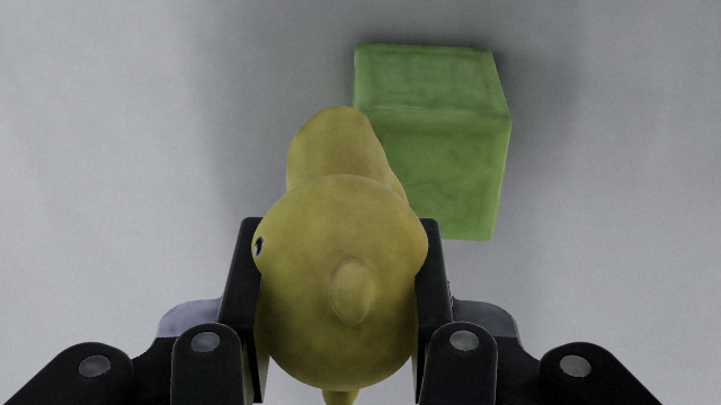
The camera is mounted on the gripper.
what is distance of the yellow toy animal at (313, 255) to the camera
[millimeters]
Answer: 149
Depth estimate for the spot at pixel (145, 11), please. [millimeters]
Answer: 304
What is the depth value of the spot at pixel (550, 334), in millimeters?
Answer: 394
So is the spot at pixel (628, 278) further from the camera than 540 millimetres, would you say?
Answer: No.
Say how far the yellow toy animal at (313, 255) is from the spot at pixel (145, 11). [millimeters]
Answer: 191
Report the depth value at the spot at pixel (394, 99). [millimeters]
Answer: 275
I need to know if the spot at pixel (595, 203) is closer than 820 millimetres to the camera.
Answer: Yes.
